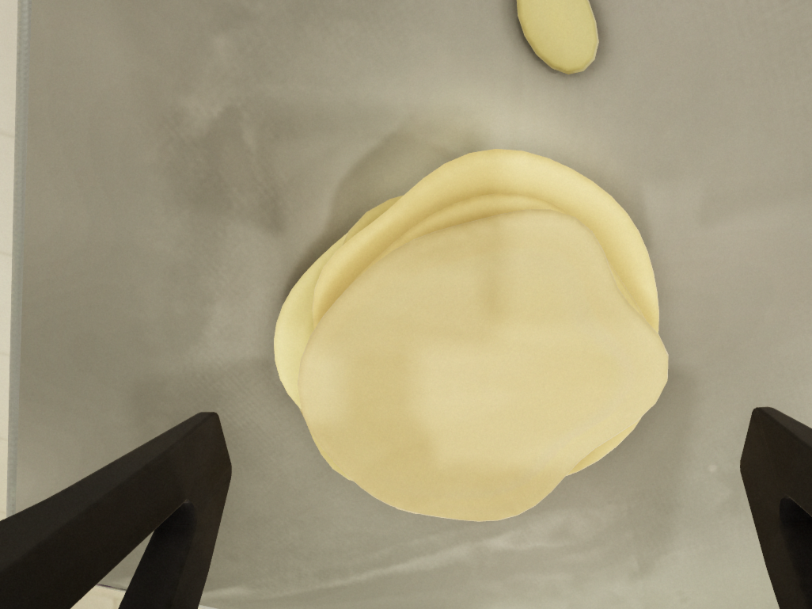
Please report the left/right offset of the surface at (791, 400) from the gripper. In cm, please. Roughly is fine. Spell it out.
Right by eight centimetres.
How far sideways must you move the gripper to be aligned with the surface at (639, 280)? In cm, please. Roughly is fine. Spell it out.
Right by three centimetres.
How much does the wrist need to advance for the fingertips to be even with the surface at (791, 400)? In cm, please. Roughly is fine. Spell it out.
Five centimetres.
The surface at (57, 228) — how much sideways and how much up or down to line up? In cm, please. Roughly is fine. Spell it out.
Left by nine centimetres; up by two centimetres.
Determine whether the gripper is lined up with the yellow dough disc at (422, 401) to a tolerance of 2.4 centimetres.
Yes.
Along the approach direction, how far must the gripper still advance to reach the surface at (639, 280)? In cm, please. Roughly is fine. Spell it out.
Three centimetres.
